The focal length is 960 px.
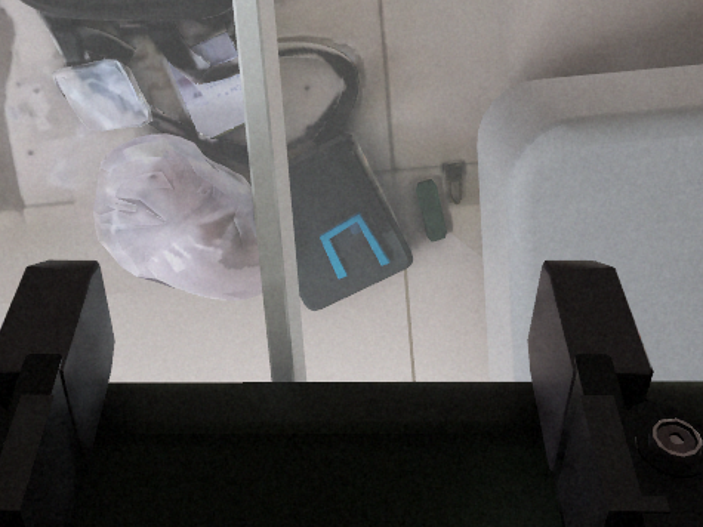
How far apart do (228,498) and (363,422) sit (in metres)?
0.02

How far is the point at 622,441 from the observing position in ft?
0.31

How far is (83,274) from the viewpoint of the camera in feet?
0.37

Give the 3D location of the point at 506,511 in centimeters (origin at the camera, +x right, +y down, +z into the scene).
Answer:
(1.9, 3.1, 12.2)

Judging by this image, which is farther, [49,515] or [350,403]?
[350,403]

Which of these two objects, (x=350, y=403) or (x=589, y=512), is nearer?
(x=589, y=512)

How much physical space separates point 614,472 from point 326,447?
3.9cm

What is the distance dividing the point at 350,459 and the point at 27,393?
0.131ft

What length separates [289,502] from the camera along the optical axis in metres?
0.12

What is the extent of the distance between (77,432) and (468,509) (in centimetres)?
4.8

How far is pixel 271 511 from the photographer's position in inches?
4.78

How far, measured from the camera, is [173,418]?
12.1cm

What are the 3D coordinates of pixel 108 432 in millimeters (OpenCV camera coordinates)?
(-30, 21, 119)

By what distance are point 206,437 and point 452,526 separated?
0.03 m

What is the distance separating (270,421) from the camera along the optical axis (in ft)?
0.39

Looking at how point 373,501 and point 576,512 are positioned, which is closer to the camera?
point 576,512

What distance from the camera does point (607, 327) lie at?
0.11 metres

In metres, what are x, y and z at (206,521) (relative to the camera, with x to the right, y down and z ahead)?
(-0.018, 0.032, 0.122)

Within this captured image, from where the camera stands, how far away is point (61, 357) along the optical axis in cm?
10.3

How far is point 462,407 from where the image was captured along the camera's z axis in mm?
123
